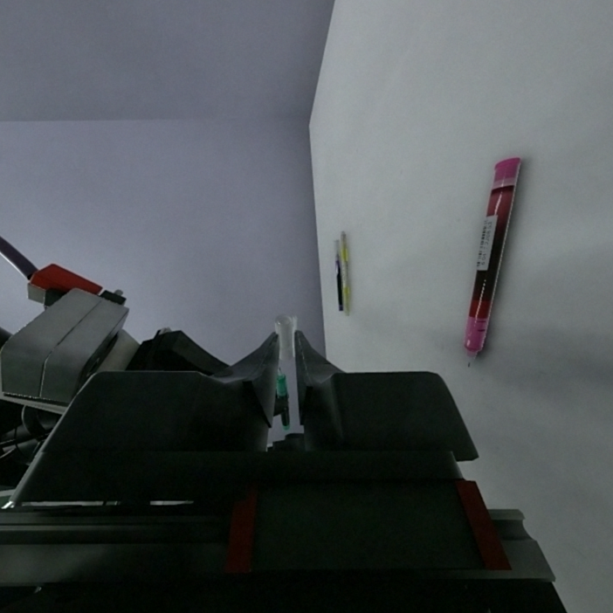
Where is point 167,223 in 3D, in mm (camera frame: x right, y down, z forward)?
(-404, -229, 549)

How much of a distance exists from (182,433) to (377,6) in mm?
399

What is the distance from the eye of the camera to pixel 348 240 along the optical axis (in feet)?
1.180

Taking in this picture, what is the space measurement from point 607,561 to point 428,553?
6.54 inches

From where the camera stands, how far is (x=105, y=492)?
0.070 feet

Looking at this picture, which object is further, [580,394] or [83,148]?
[83,148]

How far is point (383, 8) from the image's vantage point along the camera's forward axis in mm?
222

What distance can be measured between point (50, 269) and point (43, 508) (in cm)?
13.4

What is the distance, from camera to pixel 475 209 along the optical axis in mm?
143

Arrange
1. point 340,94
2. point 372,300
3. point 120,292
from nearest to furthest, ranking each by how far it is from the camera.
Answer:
point 120,292
point 372,300
point 340,94

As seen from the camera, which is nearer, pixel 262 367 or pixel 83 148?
pixel 262 367

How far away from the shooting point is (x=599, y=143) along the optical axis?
0.093 meters

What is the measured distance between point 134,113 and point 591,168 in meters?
0.813

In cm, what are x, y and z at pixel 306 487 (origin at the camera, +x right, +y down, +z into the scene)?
(0.0, 2.4, 2.4)

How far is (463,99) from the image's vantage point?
14.7 cm

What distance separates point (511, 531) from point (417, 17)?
1.016ft

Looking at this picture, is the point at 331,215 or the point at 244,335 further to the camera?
the point at 244,335

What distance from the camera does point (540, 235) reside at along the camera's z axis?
112 millimetres

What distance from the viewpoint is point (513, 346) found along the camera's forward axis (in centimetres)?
12.5

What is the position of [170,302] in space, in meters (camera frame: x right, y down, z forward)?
(-0.414, -0.006, 0.567)

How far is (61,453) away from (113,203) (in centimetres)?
76.7

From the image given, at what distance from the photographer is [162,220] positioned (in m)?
0.547

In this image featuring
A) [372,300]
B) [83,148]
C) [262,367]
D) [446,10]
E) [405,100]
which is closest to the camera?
[262,367]
